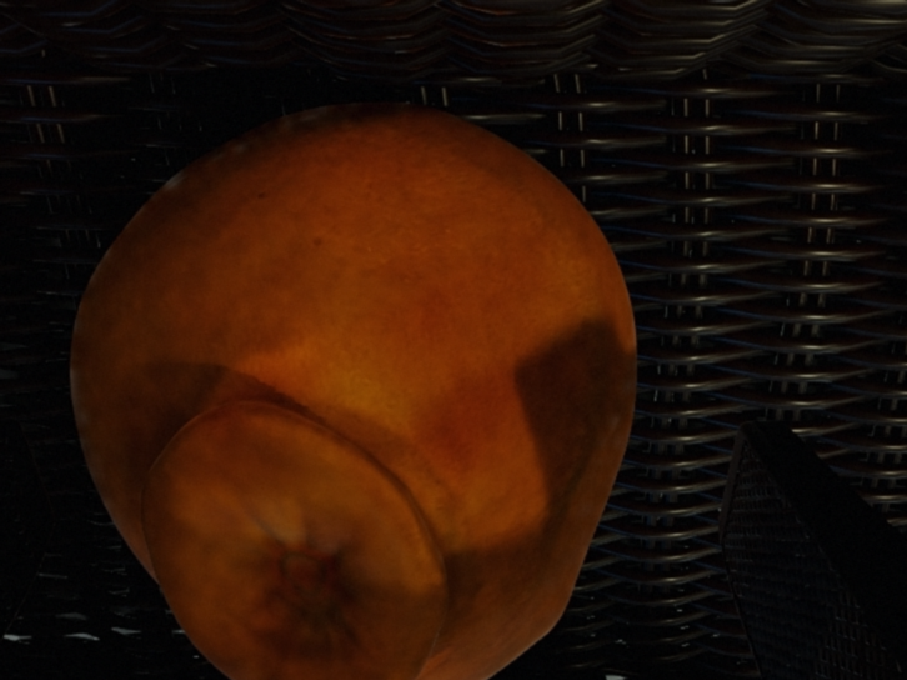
Find the left/right offset of the spot at (758,188) relative to the tips of the gripper.
For the spot at (758,188): 2.3 inches right.
How big is the gap between the gripper tips and the spot at (901,411)?
3.8 inches, roughly.
What's the left-right separation from the fingertips to the spot at (551,23)?
Maybe 0.9 inches right.
Estimate the camera's range to the spot at (758,188).
5.5 inches, roughly.
